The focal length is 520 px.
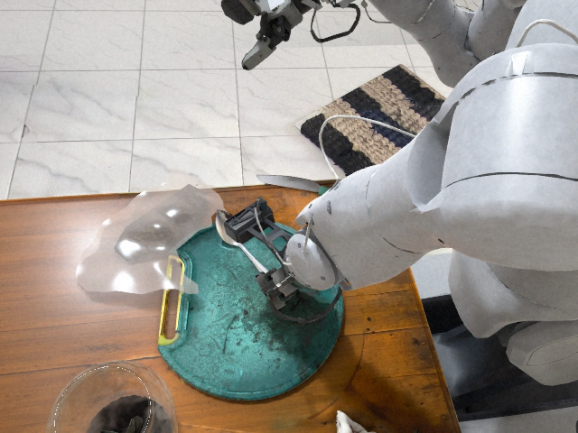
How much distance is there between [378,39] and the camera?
2498 millimetres

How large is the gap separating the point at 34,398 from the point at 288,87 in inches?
69.65

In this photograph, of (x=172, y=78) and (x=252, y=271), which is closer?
(x=252, y=271)

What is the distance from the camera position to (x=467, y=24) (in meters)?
0.88

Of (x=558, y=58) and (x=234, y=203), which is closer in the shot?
(x=558, y=58)

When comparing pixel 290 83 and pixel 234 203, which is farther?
pixel 290 83

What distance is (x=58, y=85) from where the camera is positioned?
2.15m

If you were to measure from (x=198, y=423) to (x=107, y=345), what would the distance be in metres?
0.18

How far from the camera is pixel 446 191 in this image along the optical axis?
296 millimetres

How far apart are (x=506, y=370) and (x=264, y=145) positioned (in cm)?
122.6

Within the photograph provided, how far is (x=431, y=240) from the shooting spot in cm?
36.0

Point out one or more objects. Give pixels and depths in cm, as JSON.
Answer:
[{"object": "large glass jar", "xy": [66, 409], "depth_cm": 65.1}, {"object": "knife", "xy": [298, 183], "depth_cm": 97.5}]

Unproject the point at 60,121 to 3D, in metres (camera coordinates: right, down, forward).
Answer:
(-0.899, -0.376, 2.041)

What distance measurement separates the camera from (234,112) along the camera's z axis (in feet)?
7.05

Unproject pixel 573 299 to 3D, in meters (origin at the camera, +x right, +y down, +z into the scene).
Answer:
(0.388, 0.114, 0.705)

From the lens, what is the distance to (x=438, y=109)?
225.1cm

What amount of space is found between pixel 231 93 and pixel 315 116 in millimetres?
375

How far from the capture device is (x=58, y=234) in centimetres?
87.6
